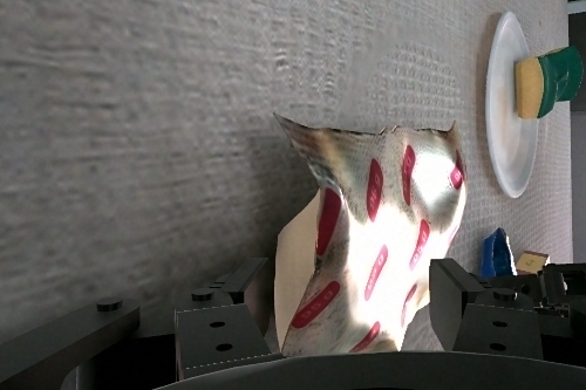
(1) What's the distance between the gripper's fingertips and the yellow green sponge at (539, 73)?
Solution: 36.0 centimeters.
(2) Should you shift left or right to be lined up with the white plate at (512, 171)?
Solution: Right.
(3) Which of the foil packet at (390, 184) and pixel (472, 40) sits nearer to my fingertips?
Solution: The foil packet at (390, 184).
(4) The white plate at (512, 171): how far in front of the fingers, along the direction the hand points?
Solution: 29.6 centimeters.
(5) Tell me how to nudge the arm so it's aiming right at pixel (265, 36).
Solution: 3.2 centimeters left; 8.8 centimeters up.
(6) Next target pixel (268, 127): what gripper-frame move gets the fingertips there?
Solution: 3.0 centimeters left; 5.4 centimeters up; 2.6 centimeters forward.
